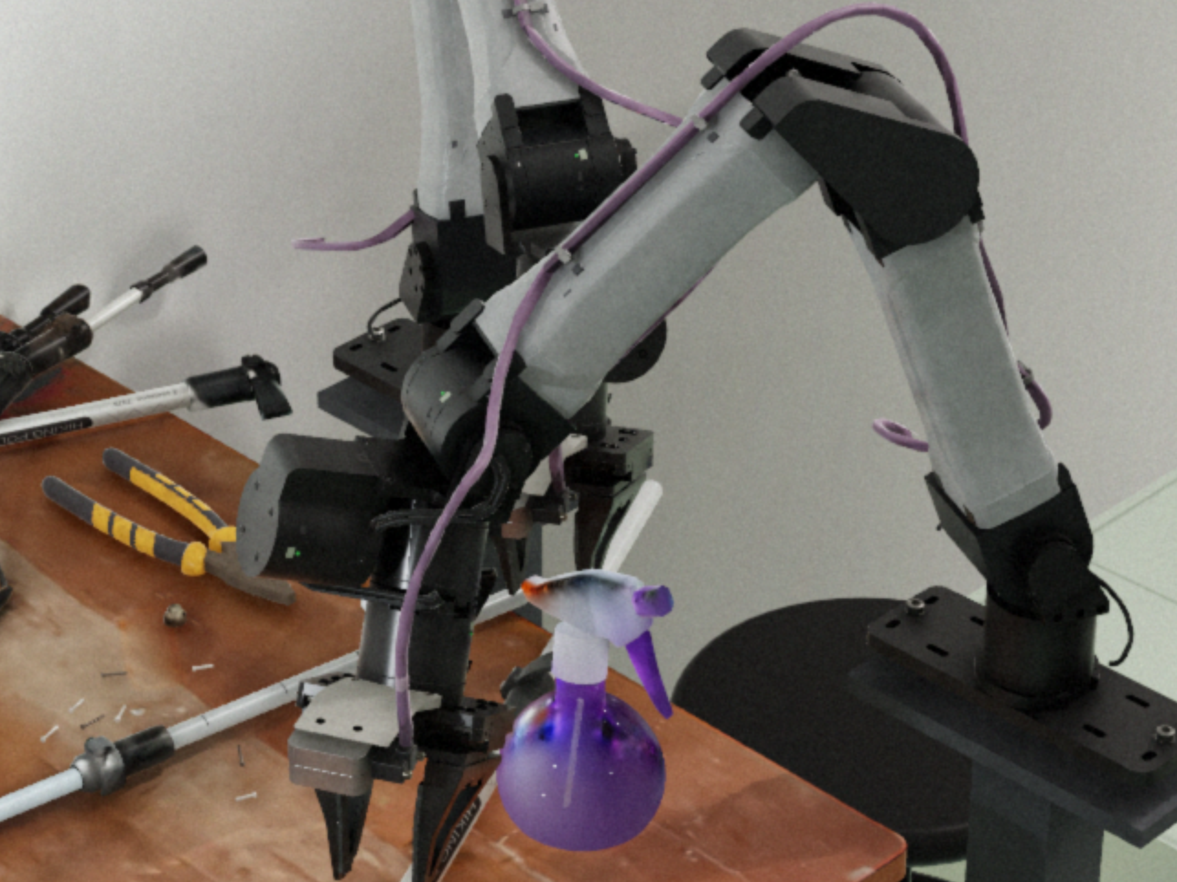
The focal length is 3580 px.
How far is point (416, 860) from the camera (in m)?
1.84
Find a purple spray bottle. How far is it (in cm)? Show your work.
Position in the image: (597, 758)
Endpoints: (520, 712), (640, 832)
Span in the image = √((640 - 520)² + (832 - 712)²) = 170 px
True span ≈ 9.2 cm
Distance = focal length · true span / span in the image = 3580 · 9.2 / 170 = 193.7 cm
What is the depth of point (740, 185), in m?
1.79
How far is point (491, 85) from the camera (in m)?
2.07
